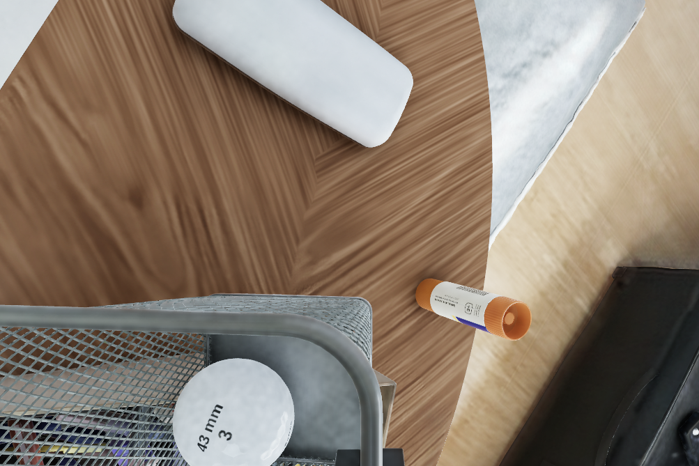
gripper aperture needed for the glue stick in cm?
Close to 2.6 cm.
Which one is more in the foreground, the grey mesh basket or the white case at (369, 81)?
I'd say the grey mesh basket.
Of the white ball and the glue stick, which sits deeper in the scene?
The glue stick, it's more distant.
